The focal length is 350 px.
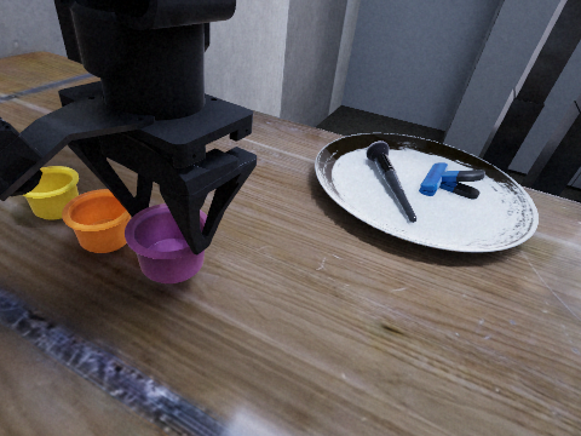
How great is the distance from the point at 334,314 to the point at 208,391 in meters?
0.117

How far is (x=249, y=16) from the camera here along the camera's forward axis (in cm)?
147.6

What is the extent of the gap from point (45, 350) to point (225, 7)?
0.251 meters

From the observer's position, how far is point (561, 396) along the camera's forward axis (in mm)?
262

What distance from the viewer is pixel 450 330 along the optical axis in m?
0.295

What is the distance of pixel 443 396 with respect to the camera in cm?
24.9

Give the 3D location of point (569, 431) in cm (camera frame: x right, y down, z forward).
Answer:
(18.3, 14.1, 24.3)

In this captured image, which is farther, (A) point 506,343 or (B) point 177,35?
(A) point 506,343

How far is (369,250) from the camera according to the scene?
360mm

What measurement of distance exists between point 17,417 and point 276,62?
74.20 inches

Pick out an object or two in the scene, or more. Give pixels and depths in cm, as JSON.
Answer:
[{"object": "black makeup brush", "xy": [374, 149], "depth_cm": 48.1}]

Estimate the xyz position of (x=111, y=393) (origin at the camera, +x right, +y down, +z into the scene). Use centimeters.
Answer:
(-11.7, 11.4, 21.8)

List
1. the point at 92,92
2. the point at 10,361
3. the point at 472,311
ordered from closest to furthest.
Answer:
the point at 92,92 → the point at 10,361 → the point at 472,311

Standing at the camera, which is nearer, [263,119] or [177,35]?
[177,35]

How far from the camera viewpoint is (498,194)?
46.2 centimetres

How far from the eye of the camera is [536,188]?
670 millimetres

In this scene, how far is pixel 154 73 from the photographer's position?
0.166 metres

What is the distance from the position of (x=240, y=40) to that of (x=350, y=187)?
1.291 m
